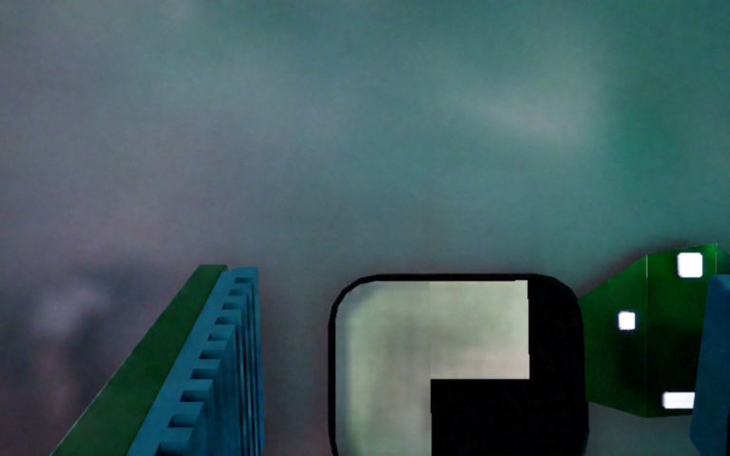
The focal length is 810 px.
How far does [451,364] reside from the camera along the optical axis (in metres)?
0.14

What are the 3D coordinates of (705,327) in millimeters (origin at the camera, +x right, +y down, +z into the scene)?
(42, 12, 98)

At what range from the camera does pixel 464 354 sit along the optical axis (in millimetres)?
138

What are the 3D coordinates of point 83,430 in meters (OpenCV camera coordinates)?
(-0.021, 0.015, 0.060)

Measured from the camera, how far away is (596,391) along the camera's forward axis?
13.7cm

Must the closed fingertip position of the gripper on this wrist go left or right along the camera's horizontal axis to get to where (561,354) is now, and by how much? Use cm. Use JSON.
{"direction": "right", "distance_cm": 2.0}

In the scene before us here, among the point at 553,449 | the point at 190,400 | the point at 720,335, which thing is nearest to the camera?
the point at 190,400

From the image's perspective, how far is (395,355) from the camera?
138mm

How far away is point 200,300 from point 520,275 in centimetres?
7.0

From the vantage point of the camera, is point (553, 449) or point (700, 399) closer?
point (700, 399)

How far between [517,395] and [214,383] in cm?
7.9

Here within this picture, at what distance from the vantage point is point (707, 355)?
0.321 feet

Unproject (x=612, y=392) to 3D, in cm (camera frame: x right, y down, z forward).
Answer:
(4.2, 2.8, 13.7)

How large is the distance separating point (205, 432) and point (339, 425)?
0.07 metres

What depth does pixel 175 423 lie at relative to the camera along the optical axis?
0.206 feet

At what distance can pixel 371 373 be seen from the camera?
0.14m

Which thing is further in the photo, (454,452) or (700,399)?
(454,452)

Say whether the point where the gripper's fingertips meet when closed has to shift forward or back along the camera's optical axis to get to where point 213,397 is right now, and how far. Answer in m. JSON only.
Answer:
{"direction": "back", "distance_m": 0.032}

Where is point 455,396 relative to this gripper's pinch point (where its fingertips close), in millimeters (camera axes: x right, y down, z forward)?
(2, 13, 37)

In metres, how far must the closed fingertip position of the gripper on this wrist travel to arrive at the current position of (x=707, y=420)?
0.03

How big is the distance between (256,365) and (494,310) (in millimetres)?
55

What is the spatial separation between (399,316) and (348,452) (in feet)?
0.08

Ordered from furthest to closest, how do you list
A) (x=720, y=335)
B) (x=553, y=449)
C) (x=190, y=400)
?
(x=553, y=449)
(x=720, y=335)
(x=190, y=400)

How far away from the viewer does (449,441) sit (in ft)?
0.45

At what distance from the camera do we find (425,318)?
138mm

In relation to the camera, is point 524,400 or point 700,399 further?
point 524,400
